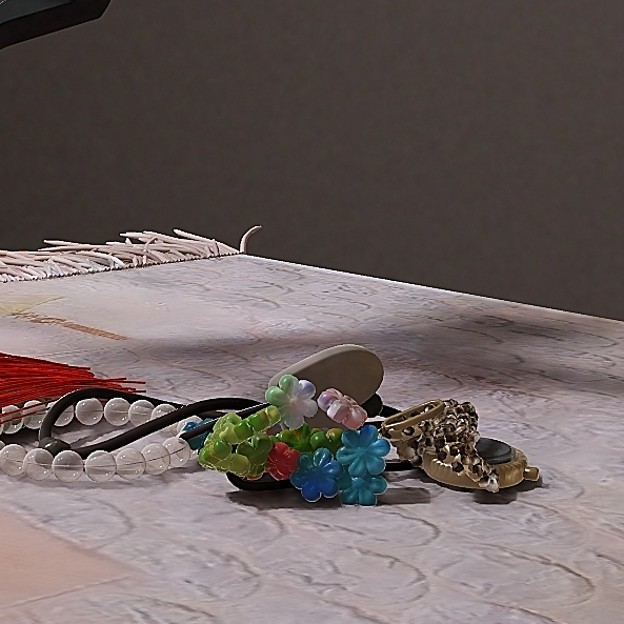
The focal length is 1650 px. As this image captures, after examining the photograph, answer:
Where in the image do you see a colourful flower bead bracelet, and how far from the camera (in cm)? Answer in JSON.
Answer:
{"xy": [274, 451], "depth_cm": 41.0}

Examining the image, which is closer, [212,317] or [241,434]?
[241,434]

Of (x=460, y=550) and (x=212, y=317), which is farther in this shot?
(x=212, y=317)

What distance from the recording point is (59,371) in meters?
0.48

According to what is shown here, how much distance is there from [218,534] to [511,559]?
6.8 cm

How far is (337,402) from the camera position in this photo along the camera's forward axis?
0.40 m

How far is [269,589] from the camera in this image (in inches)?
13.67

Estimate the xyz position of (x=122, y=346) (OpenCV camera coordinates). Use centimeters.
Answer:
(-6.6, 1.2, 57.9)

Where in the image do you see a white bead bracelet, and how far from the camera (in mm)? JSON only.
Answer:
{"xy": [13, 458], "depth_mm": 420}

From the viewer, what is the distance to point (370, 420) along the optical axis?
484 mm

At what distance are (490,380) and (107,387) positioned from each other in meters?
0.13

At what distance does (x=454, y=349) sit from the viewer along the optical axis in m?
0.58

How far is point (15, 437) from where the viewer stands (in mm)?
462

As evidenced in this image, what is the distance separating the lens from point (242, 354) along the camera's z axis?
1.881ft

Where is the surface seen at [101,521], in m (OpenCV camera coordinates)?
(-0.050, 0.050, 0.391)

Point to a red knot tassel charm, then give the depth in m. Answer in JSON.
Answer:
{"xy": [35, 378], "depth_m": 0.476}

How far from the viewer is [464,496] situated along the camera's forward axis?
413 mm

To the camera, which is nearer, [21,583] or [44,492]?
[21,583]

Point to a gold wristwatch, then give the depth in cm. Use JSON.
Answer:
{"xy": [449, 421], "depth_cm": 41.6}

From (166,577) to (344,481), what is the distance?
0.221 feet

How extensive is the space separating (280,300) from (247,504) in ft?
0.89
